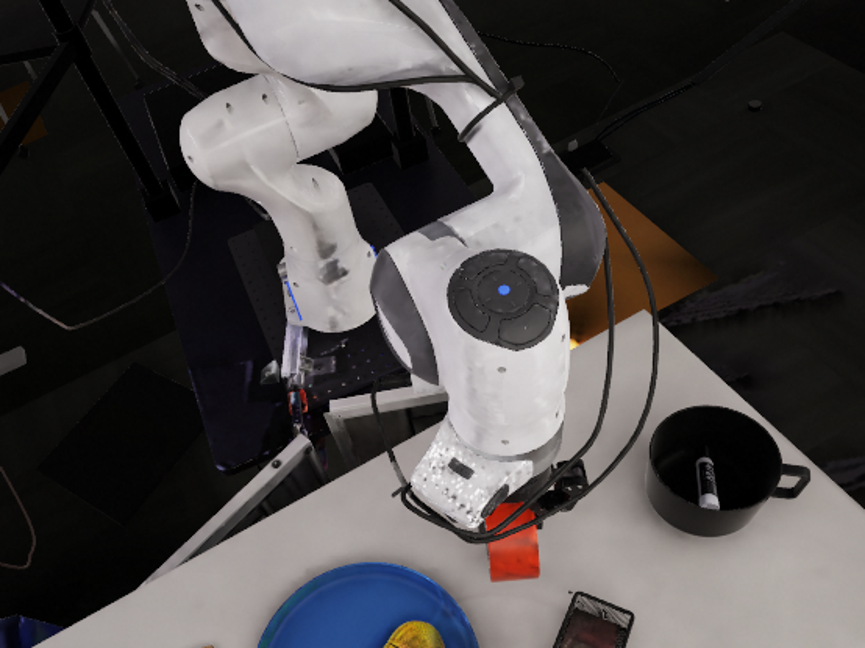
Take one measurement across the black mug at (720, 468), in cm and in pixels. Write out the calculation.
True span ≈ 14.0 cm
Endpoints: (670, 524), (760, 424)
Span in the image = √((760 − 670)² + (524 − 424)²) = 135 px
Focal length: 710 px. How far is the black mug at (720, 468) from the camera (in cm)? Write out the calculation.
Distance from the camera = focal length × true span ÷ span in the image = 710 × 14.0 ÷ 135 = 73.6 cm
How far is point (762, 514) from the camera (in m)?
0.777
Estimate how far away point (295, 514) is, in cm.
88.1
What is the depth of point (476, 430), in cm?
50.9
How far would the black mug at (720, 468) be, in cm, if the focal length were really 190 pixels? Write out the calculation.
Distance from the camera = focal length × true span ÷ span in the image = 190 × 14.0 ÷ 135 = 19.7 cm
